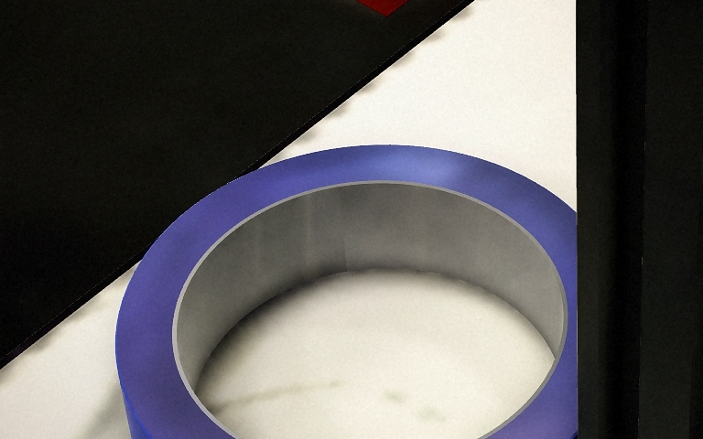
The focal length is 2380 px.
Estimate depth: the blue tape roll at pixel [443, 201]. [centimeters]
50.8
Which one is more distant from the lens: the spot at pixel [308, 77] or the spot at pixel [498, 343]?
spot at pixel [308, 77]
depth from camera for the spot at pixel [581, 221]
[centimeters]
40.3
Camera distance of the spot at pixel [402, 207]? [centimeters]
51.3
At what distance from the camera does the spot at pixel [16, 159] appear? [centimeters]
186.9
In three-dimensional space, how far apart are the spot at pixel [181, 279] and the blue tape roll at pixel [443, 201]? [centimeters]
5.9
